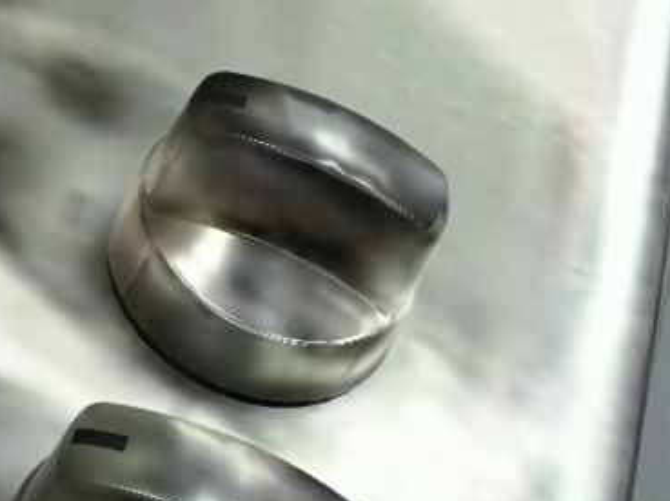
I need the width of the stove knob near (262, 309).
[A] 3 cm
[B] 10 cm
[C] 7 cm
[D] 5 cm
[D] 5 cm
